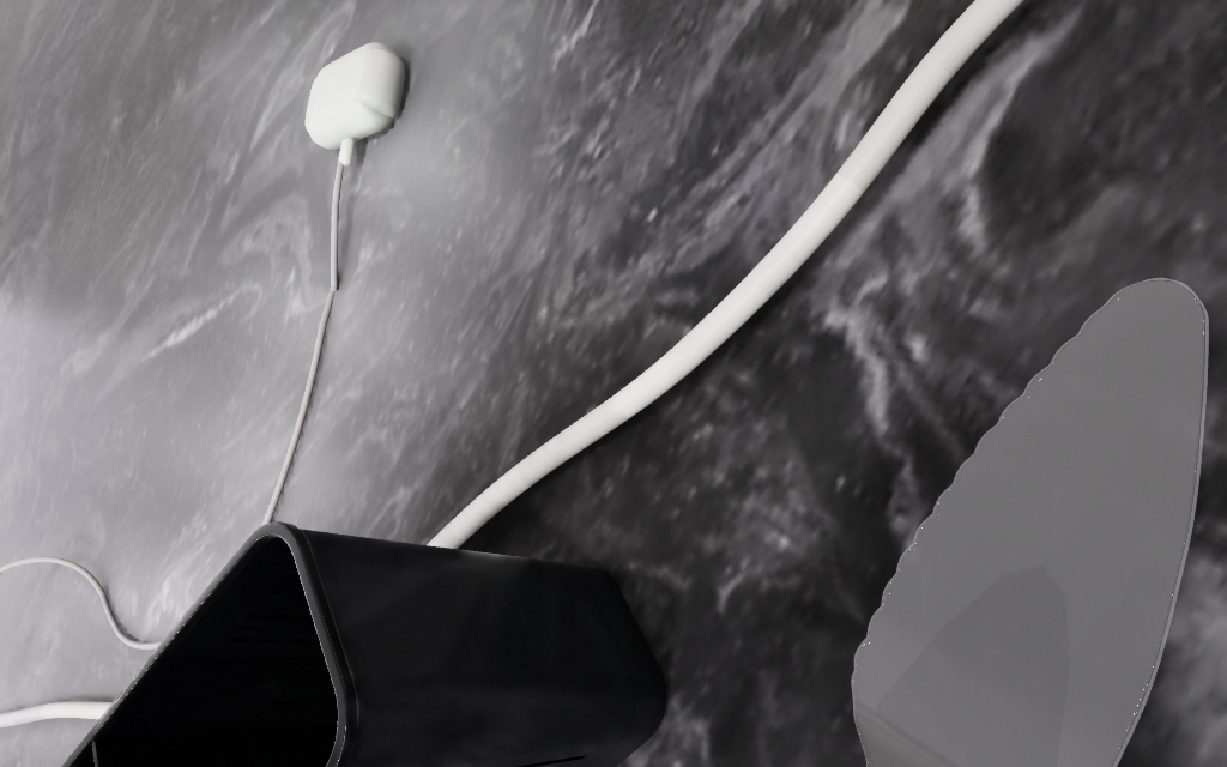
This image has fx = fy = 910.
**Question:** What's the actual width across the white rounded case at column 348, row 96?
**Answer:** 0.059 m.

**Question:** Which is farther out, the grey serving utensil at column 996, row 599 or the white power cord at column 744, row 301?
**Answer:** The white power cord.

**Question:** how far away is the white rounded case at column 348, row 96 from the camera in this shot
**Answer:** 0.419 m.

